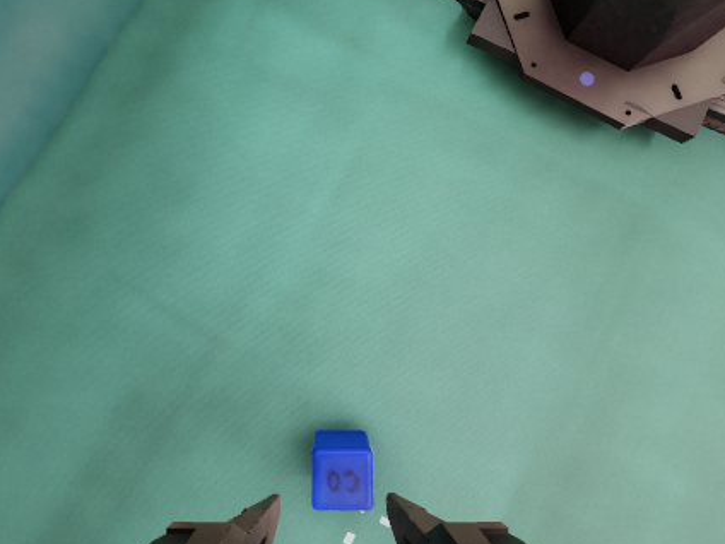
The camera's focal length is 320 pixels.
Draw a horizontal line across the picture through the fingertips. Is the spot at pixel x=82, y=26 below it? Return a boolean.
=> false
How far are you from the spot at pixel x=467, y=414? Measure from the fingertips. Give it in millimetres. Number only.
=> 126
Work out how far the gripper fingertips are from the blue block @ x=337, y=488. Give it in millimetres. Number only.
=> 21
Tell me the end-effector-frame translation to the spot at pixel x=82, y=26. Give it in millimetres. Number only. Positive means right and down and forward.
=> [-202, -345, 37]
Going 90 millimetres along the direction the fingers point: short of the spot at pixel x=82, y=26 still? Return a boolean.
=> false
